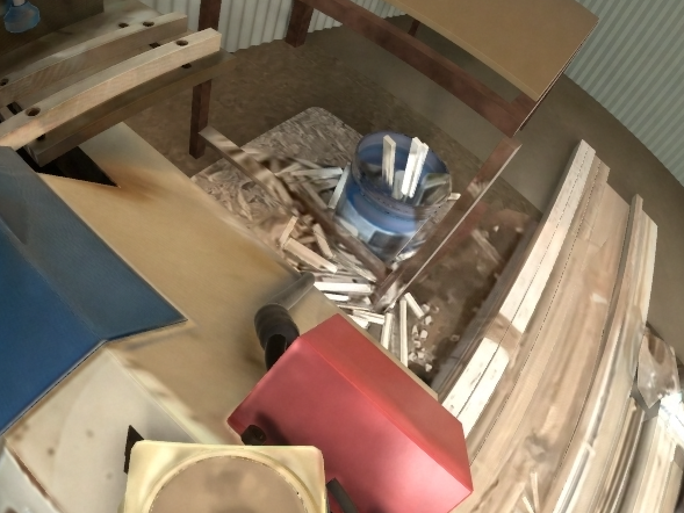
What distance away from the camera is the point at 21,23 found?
21.0 cm

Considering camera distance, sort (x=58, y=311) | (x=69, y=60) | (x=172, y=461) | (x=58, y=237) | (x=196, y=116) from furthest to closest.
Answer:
1. (x=196, y=116)
2. (x=69, y=60)
3. (x=58, y=237)
4. (x=58, y=311)
5. (x=172, y=461)

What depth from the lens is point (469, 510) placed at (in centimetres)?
112.4

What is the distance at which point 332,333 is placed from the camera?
20.2 cm

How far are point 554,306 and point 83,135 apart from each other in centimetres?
178.6

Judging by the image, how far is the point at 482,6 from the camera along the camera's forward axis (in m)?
1.14

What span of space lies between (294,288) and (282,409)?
8.07 inches

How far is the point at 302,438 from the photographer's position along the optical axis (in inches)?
6.59

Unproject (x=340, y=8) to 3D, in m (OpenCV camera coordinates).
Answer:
(0.012, -0.555, 0.891)

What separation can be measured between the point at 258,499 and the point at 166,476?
0.094 ft

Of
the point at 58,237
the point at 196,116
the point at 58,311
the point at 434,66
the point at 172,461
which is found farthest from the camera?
the point at 196,116

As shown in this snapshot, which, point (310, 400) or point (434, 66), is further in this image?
point (434, 66)

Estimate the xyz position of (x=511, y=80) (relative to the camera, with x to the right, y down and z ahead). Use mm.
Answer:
(391, -397, 906)

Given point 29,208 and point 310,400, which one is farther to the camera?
point 29,208

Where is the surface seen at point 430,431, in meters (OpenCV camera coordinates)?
(0.040, 0.075, 0.180)

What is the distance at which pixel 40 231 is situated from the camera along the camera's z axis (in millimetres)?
186

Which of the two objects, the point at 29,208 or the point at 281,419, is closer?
the point at 281,419

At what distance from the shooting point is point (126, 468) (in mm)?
117

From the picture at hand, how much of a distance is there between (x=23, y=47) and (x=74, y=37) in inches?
2.14

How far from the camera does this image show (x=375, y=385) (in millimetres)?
181

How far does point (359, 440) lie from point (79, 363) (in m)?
0.11

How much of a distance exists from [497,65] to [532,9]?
73.2 centimetres

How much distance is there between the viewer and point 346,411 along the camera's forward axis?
164 millimetres
